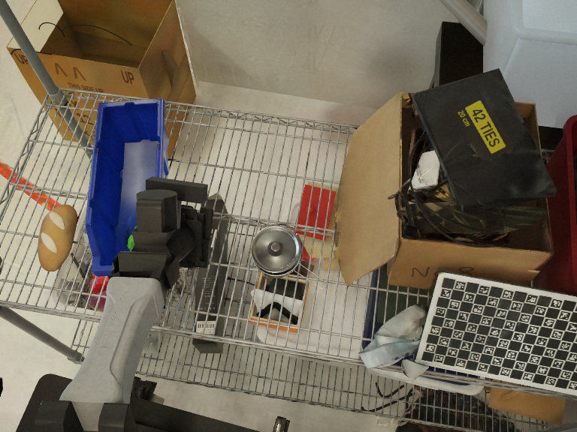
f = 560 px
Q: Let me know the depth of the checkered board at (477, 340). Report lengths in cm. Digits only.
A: 100.1
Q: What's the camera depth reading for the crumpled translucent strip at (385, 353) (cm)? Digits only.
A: 102.3
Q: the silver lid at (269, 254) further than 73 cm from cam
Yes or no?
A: yes
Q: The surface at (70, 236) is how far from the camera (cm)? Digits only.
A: 114.4
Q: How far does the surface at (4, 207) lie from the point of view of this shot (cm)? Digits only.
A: 123.1
